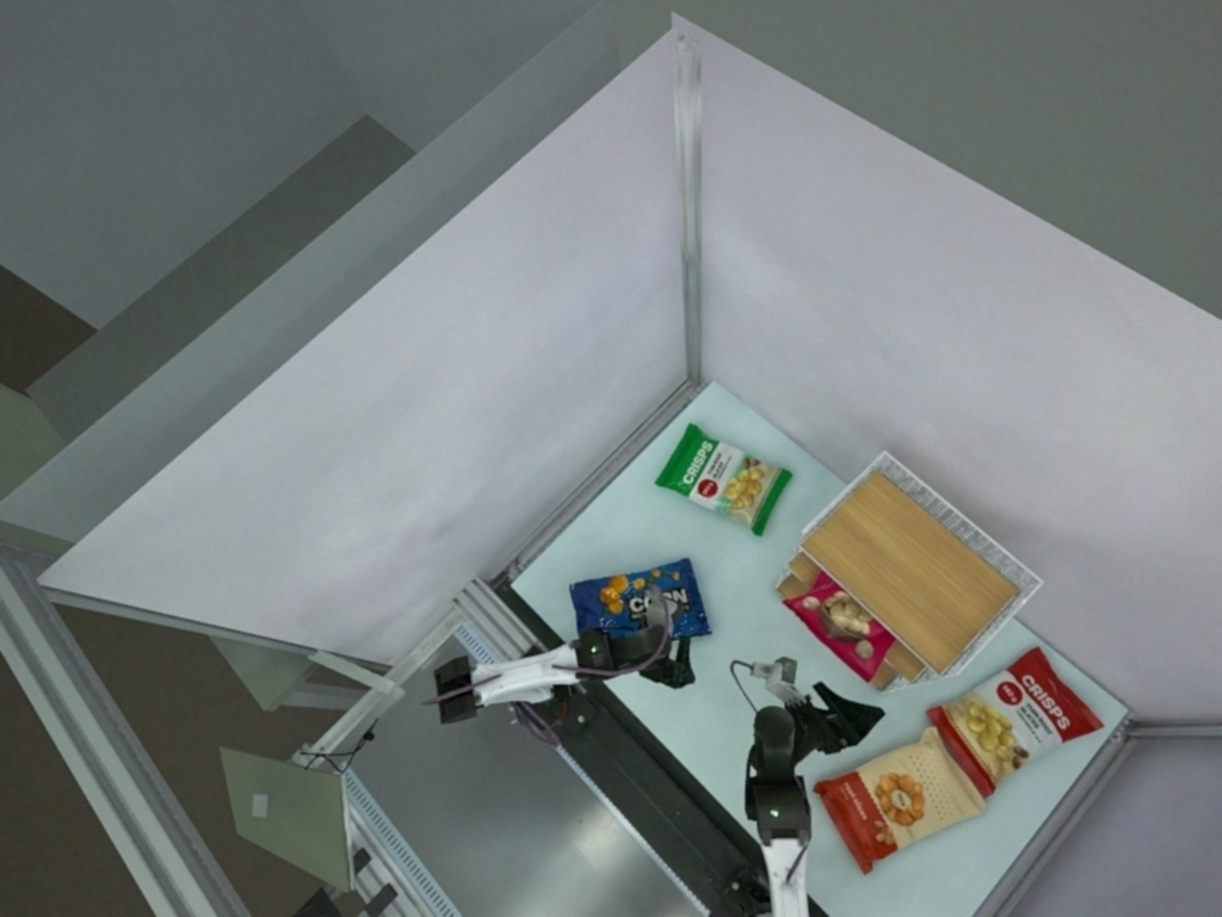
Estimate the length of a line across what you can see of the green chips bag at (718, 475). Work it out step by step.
Actual size ≈ 26.4 cm
Opposite edges: (673, 452), (775, 504)
Apparent size = sqrt((775 - 673)^2 + (504 - 452)^2) = 114 px
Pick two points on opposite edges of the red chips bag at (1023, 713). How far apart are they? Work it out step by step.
Actual size ≈ 26.6 cm
Opposite edges: (954, 755), (1067, 687)
Apparent size = sqrt((1067 - 954)^2 + (755 - 687)^2) = 132 px
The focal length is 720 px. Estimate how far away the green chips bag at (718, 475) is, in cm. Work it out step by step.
Depth = focal length * actual size / apparent size = 720 * 26.4 / 114 = 166.7 cm
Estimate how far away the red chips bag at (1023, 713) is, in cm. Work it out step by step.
Depth = focal length * actual size / apparent size = 720 * 26.6 / 132 = 145.1 cm
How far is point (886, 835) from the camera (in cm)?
137.0
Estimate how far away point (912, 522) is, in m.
1.21
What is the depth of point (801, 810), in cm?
100.8
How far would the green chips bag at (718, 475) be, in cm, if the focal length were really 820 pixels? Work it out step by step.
Depth = focal length * actual size / apparent size = 820 * 26.4 / 114 = 189.9 cm
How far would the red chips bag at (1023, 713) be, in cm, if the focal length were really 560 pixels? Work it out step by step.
Depth = focal length * actual size / apparent size = 560 * 26.6 / 132 = 112.8 cm
